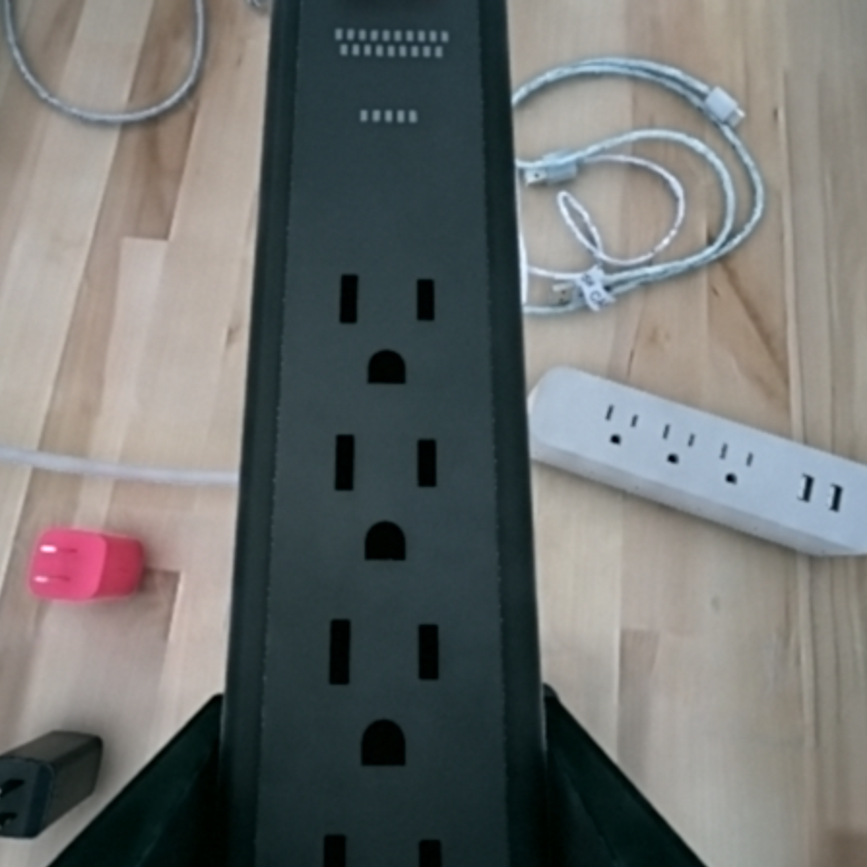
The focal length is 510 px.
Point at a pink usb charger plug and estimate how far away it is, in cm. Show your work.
Location: (74, 578)
Edge pixels: (81, 601), (90, 531)
Apparent size = √((90 - 81)² + (601 - 531)²) = 71 px
Real size ≈ 3.1 cm
Distance = focal length × real size / apparent size = 510 × 3.1 / 71 = 22.3 cm
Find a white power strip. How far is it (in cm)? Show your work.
Location: (769, 499)
Edge pixels: (689, 511), (721, 417)
Apparent size = √((721 - 689)² + (511 - 417)²) = 99 px
Real size ≈ 5.0 cm
Distance = focal length × real size / apparent size = 510 × 5.0 / 99 = 25.8 cm
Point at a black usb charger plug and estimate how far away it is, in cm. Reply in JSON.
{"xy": [10, 780], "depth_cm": 21.5}
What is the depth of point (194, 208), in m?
0.32
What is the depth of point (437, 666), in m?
0.07
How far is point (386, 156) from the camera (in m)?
0.09
